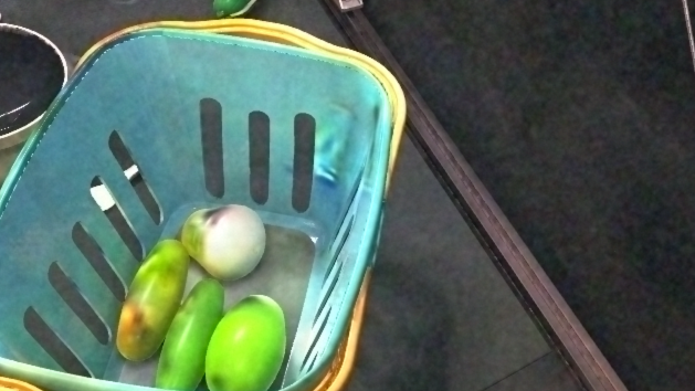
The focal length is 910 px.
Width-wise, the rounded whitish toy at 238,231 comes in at 5 cm.
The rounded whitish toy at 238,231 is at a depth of 57 cm.
